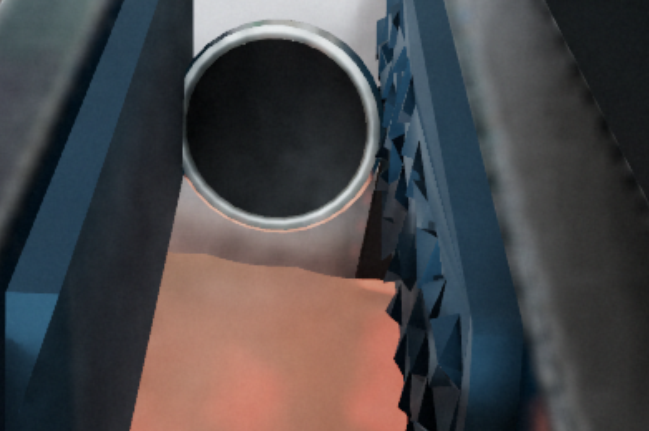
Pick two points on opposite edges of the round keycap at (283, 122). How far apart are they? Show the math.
Actual size ≈ 1.6 cm
Opposite edges: (283, 20), (283, 232)
Size in pixels = 232 - 20 = 212 px
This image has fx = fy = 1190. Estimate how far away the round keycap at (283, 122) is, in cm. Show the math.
Distance from the camera = focal length × actual size / size in pixels = 1190 × 1.6 / 212 = 9.0 cm
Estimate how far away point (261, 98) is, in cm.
9.0
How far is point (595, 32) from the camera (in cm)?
16.5
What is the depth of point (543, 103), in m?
0.061
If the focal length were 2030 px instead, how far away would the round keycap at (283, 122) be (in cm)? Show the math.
Distance from the camera = focal length × actual size / size in pixels = 2030 × 1.6 / 212 = 15.3 cm
